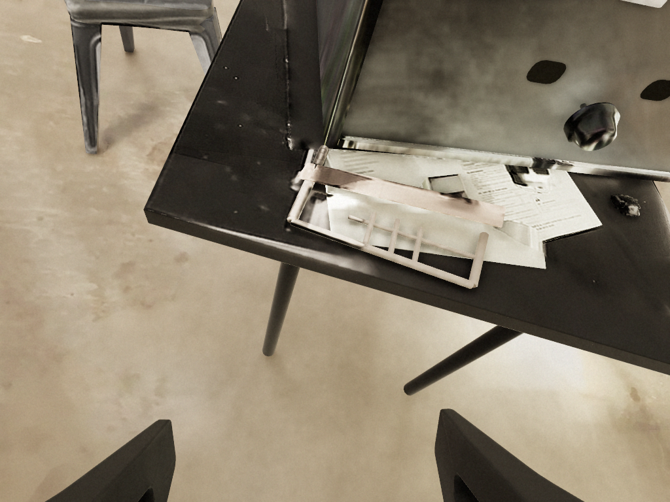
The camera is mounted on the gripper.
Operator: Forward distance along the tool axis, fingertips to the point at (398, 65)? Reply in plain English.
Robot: It's 33.7 cm.
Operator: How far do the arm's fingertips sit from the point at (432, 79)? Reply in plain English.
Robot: That's about 37.4 cm.
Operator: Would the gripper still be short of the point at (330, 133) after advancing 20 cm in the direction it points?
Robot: yes
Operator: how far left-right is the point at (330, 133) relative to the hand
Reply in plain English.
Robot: Roughly 1.7 cm to the right.
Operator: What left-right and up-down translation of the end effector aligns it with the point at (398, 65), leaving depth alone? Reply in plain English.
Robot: You'd go 7.6 cm to the right and 9.2 cm up.
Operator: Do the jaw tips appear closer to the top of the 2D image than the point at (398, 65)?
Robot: No.
